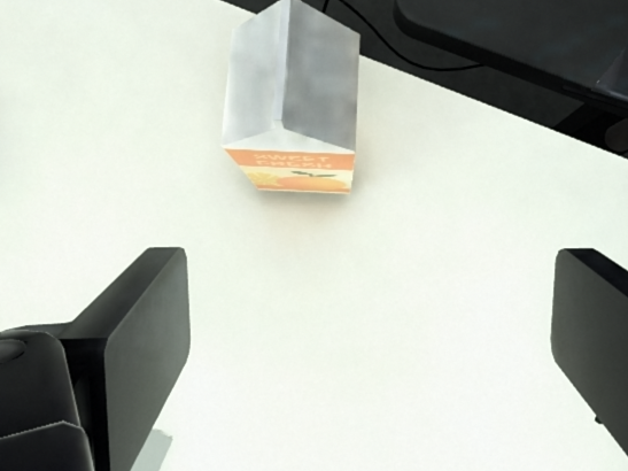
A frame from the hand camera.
Should the end effector go left or right so it's aligned with the toy juice carton seen at x=273, y=68?
A. right B. left
B

Along the hand's own axes, what displacement gets it to the surface at x=586, y=151?
A. 102 mm left, 7 mm up, 132 mm forward B. 102 mm right, 7 mm up, 132 mm forward
B

how far till the fingertips are even with the surface at x=426, y=322
A. 52 mm B. 74 mm C. 106 mm D. 150 mm
C

How far should the hand move laterally to line up with the surface at x=426, y=322?
A. 31 mm left B. 31 mm right
B

Sighting down the gripper, is the surface at x=334, y=412 within 48 mm of that line?
A. Yes B. No
B

